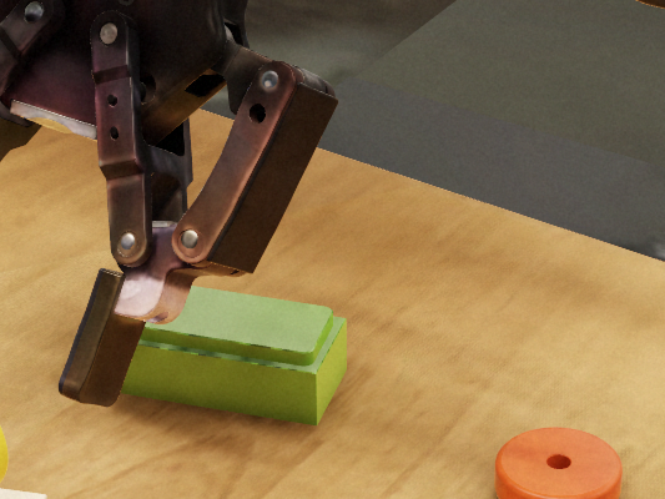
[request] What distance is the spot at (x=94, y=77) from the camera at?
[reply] 76.3 cm
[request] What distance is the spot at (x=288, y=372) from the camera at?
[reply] 84.7 cm
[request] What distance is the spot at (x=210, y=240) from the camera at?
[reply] 74.4 cm
